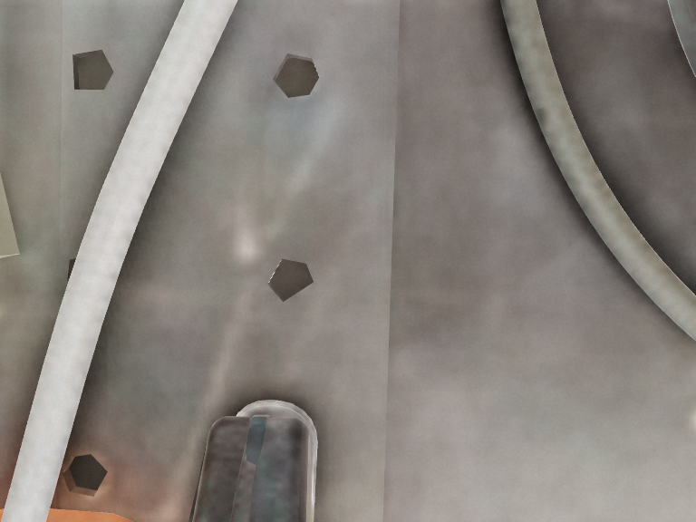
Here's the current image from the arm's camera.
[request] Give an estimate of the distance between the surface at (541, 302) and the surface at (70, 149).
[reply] 2.6 inches
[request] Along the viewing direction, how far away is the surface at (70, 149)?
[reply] 4.0 inches
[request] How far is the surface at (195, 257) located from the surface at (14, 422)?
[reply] 1.2 inches
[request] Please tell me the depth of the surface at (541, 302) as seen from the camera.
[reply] 4.5 inches
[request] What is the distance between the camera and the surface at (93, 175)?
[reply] 4.0 inches
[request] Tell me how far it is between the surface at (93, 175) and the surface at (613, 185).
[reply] 2.7 inches
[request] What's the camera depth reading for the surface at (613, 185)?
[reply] 4.5 inches
